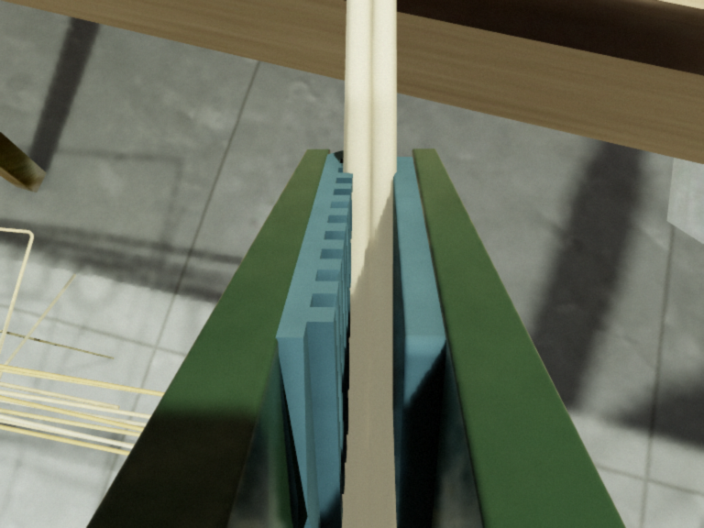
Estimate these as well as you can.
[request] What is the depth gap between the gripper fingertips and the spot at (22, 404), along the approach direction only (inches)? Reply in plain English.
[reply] It's 8.1 inches.
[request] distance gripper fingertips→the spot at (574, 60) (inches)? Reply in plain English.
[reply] Close to 6.5 inches.
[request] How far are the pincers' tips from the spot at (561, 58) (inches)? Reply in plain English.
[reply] Around 6.4 inches, I'd say.
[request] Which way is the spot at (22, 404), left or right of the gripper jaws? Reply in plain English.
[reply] Left, I think.
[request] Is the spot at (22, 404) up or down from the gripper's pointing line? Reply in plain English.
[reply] It's down.
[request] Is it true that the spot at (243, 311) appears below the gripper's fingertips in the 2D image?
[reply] Yes.
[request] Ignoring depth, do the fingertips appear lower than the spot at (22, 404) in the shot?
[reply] No.
